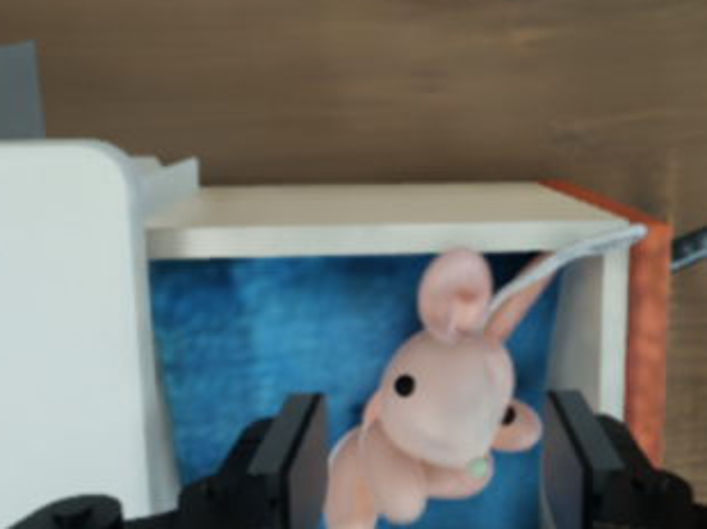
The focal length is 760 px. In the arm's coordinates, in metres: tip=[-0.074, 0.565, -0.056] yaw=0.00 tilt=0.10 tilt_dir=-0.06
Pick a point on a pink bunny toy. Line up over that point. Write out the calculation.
Pink bunny toy: pixel (470, 388)
Where the gripper would land: (427, 415)
Offset right in the picture ≈ 0.009 m
Offset up in the picture ≈ 0.005 m
Picture right, in the arm's axes = (cos(yaw), sin(yaw)) = (cos(0.00), sin(0.00)) = (1.000, 0.000)
Picture up, in the arm's axes = (-sin(yaw), cos(yaw)) = (0.000, 1.000)
Move = offset right · picture right + offset up · picture up = 0.009 · (1.000, 0.000) + 0.005 · (0.000, 1.000) = (0.009, 0.005) m
Target = tip + move = (-0.074, 0.565) + (0.009, 0.005) = (-0.065, 0.570) m
Distance to move = √(0.009² + 0.005²) = 0.010 m
Lined up before moving (within 0.02 m)? 0.010 < 0.02, so yes
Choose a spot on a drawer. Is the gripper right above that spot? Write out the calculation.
Drawer: pixel (614, 354)
Where the gripper would land: (427, 415)
Offset right in the picture ≈ 0.042 m
Offset up in the picture ≈ 0.011 m
Picture right, in the arm's axes = (cos(yaw), sin(yaw)) = (cos(0.00), sin(0.00)) = (1.000, 0.000)
Picture up, in the arm's axes = (-sin(yaw), cos(yaw)) = (0.000, 1.000)
Move = offset right · picture right + offset up · picture up = 0.042 · (1.000, 0.000) + 0.011 · (0.000, 1.000) = (0.042, 0.011) m
Target = tip + move = (-0.074, 0.565) + (0.042, 0.011) = (-0.032, 0.576) m
Distance to move = √(0.042² + 0.011²) = 0.043 m
Lined up (within 0.02 m)? 0.043 ≥ 0.02, so no
